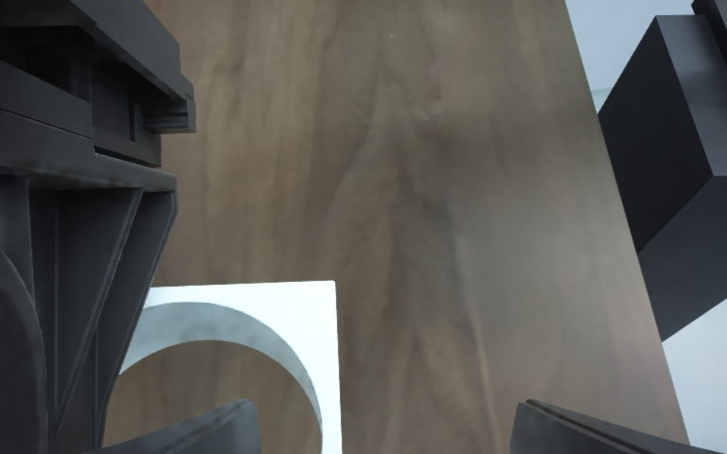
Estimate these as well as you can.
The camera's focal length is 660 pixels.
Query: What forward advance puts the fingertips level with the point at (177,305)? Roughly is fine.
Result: 2 in
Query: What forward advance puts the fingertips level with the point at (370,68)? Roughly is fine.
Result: 11 in
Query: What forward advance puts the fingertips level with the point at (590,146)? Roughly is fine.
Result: 9 in
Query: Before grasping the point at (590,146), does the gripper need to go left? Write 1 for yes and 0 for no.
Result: 0
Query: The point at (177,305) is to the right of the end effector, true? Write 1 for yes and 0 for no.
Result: 0
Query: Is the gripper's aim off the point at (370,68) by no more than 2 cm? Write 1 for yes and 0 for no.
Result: 0
